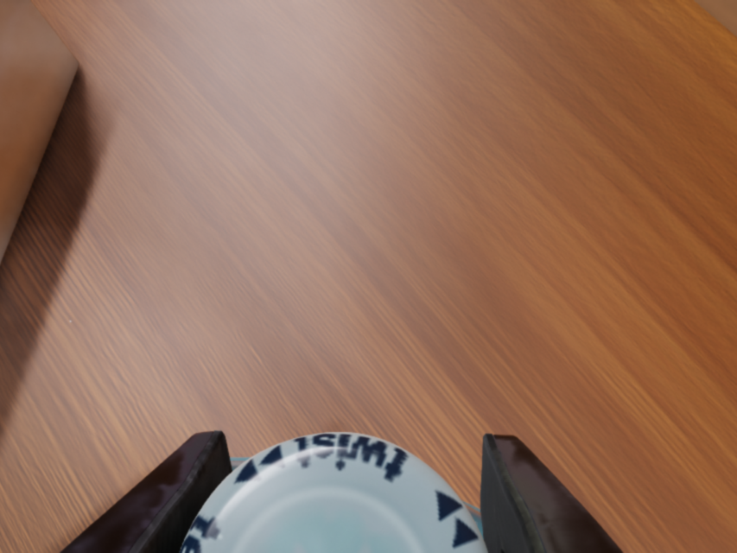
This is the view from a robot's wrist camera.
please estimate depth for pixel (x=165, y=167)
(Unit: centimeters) around 37.2 centimetres
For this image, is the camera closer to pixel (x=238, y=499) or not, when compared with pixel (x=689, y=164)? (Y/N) Y
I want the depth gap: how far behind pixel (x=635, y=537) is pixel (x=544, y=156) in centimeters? around 5.8 centimetres
